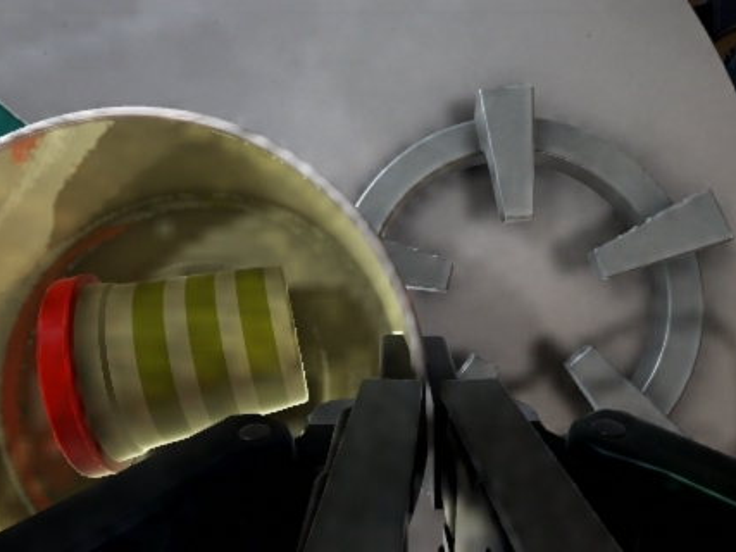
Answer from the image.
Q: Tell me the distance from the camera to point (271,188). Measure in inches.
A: 6.6 inches.
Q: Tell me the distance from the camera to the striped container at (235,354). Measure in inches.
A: 5.7 inches.
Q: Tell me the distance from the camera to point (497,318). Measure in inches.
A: 8.9 inches.
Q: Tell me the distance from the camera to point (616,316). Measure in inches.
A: 8.8 inches.
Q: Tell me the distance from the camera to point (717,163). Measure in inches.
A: 9.0 inches.
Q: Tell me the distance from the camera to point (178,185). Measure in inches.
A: 7.1 inches.
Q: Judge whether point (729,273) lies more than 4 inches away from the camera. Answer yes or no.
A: Yes.
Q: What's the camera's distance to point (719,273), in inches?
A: 8.9 inches.
